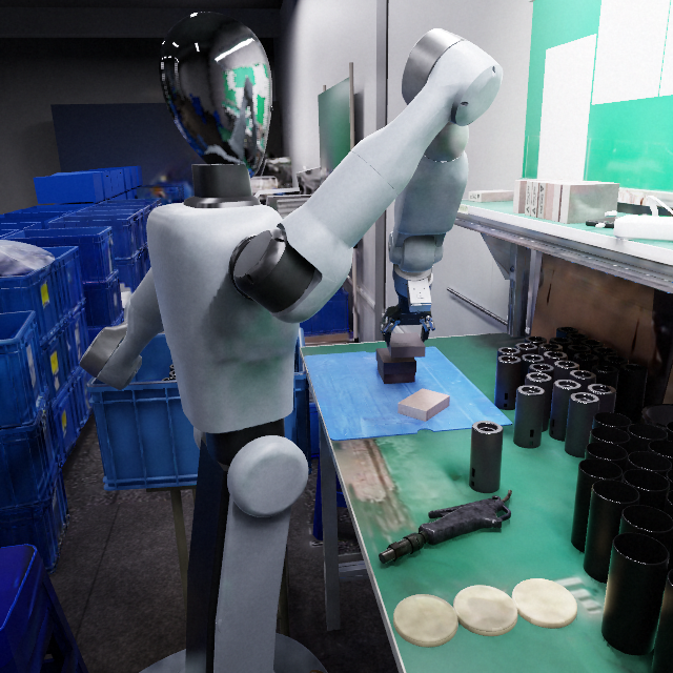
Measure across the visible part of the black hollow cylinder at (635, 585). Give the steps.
Physical size ~ 12.7 cm
Endpoints: (626, 653), (642, 534)
Size in pixels = sqrt((642 - 626)**2 + (653 - 534)**2) = 120 px
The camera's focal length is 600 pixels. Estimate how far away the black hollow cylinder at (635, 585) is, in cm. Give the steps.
Distance = focal length * physical size / size in pixels = 600 * 12.7 / 120 = 63.5 cm
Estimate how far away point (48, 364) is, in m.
2.484
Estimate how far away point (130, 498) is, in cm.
262.1
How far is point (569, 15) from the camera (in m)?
1.333
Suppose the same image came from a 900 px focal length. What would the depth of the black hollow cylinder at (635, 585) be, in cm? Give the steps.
Distance = focal length * physical size / size in pixels = 900 * 12.7 / 120 = 95.2 cm
